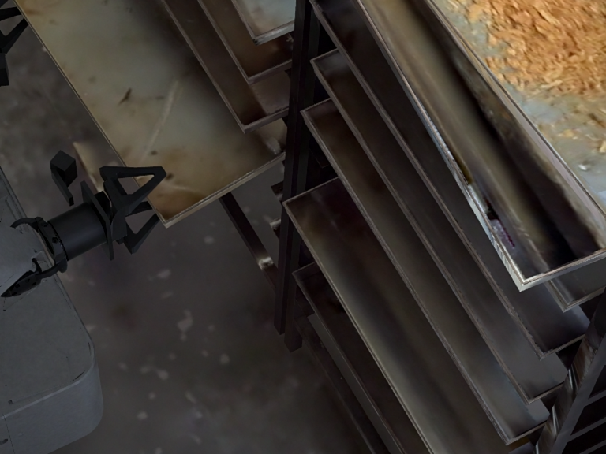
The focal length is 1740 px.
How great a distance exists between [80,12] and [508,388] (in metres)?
0.844

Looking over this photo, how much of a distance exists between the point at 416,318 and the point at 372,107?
1.081 feet

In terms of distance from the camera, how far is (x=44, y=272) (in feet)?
6.954

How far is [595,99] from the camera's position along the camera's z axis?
1.513m

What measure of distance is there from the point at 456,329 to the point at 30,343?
0.712 meters

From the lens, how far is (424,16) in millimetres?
1569

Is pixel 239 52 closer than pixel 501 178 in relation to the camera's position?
No

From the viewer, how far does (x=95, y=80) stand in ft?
7.526

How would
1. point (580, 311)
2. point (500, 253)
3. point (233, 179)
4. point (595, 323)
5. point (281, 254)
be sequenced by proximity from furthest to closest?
1. point (281, 254)
2. point (233, 179)
3. point (580, 311)
4. point (595, 323)
5. point (500, 253)

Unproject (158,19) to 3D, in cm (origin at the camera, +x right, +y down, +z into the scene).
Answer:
(-19.4, -28.1, 234.5)

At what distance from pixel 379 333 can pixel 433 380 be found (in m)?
0.088

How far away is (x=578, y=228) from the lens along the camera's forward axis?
4.821ft

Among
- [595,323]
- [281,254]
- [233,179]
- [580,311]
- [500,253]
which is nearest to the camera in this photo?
[500,253]

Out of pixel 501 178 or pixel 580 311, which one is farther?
pixel 580 311

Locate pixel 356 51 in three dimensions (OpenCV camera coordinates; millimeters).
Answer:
(56, -183, 1813)

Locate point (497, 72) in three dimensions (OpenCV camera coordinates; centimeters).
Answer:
(17.1, -13.6, 152.5)

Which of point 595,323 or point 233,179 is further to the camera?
point 233,179

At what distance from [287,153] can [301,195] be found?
0.067 meters

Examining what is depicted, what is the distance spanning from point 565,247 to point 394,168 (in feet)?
1.448

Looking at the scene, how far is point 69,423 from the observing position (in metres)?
2.437

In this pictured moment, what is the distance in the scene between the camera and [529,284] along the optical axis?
142.9 cm

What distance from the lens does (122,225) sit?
215.2 centimetres

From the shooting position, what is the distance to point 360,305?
2.129 m
